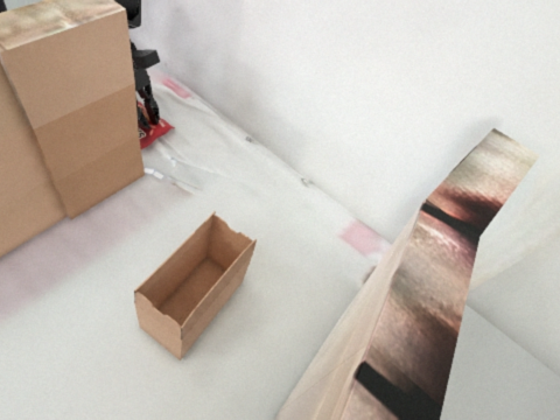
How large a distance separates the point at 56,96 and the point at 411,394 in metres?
0.648

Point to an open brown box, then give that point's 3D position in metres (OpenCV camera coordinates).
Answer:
(172, 295), at (-0.231, 0.183, 0.751)

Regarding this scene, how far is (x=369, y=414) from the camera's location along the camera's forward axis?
1.045 feet

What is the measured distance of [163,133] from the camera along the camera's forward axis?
100.6cm

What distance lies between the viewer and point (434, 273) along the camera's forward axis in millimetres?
426

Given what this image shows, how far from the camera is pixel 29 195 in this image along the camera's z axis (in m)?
0.669

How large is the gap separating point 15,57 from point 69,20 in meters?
0.107

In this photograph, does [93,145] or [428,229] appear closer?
[428,229]

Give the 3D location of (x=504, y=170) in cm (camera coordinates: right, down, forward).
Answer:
(33.0, -5.8, 56.4)

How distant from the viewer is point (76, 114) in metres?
0.625

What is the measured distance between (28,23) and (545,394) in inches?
47.99

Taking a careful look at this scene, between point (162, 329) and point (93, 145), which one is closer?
point (162, 329)

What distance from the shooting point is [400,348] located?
361 millimetres

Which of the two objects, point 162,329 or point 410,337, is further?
point 162,329

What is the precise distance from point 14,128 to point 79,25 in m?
0.200

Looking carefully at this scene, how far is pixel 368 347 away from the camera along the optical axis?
1.165ft

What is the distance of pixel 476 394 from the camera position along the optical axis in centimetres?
80.2

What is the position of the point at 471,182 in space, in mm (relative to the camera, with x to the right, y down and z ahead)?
(269, -39, 534)
